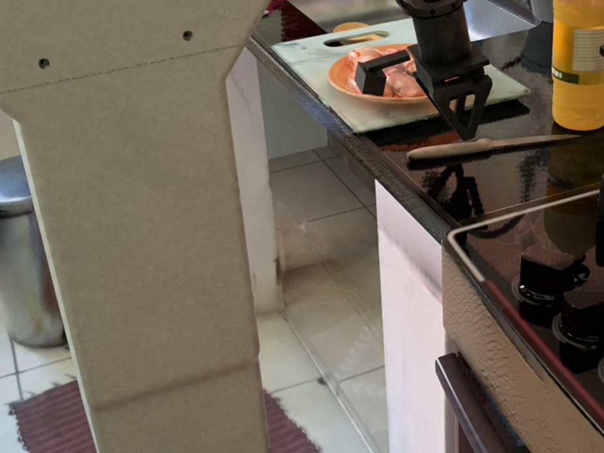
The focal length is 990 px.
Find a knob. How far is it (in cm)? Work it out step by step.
Location: (589, 321)
Edges: (589, 344), (591, 284)
Size in pixels = √((591 − 589)² + (344 − 284)²) = 60 px
Actual size ≈ 4.9 cm
Depth = focal length × actual size ÷ size in pixels = 990 × 4.9 ÷ 60 = 80.8 cm
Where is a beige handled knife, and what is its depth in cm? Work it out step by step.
Location: (489, 144)
Edges: (406, 156), (556, 134)
Size in pixels = √((556 − 406)² + (156 − 134)²) = 152 px
Actual size ≈ 18.4 cm
Depth = focal length × actual size ÷ size in pixels = 990 × 18.4 ÷ 152 = 119.8 cm
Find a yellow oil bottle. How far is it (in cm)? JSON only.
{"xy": [594, 16], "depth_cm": 109.8}
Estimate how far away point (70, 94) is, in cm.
71.2
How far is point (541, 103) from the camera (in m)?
1.258
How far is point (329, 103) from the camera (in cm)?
126.5
